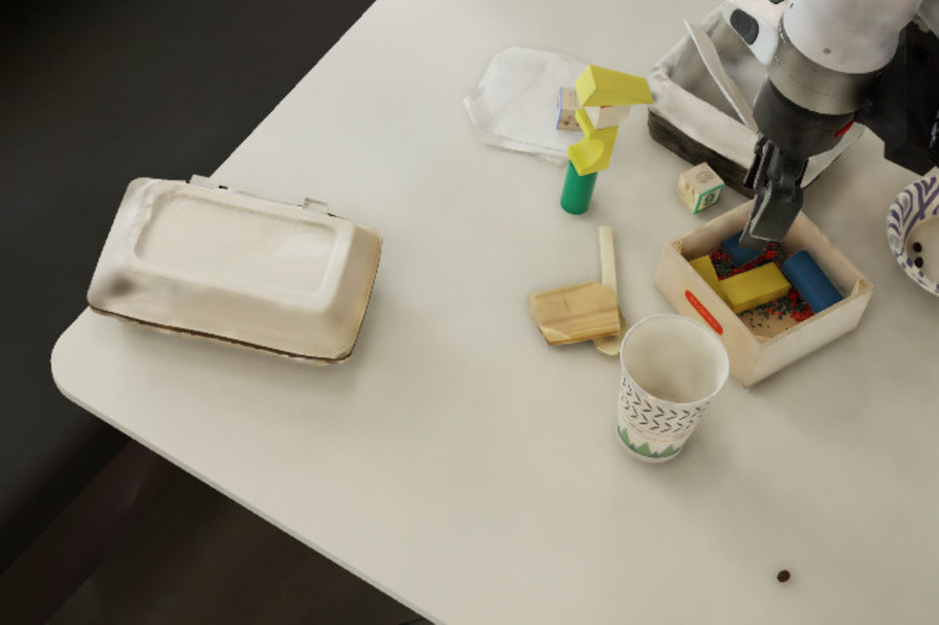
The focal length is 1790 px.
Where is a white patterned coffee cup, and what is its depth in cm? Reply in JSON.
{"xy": [678, 383], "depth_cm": 151.3}
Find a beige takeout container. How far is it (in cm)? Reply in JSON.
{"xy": [300, 275], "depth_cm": 150.9}
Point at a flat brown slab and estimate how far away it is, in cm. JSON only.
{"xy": [552, 316], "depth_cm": 158.2}
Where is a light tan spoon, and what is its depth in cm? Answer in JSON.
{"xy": [609, 276], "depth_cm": 161.4}
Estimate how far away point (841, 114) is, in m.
1.366
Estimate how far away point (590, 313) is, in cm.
158.1
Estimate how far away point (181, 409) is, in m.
1.507
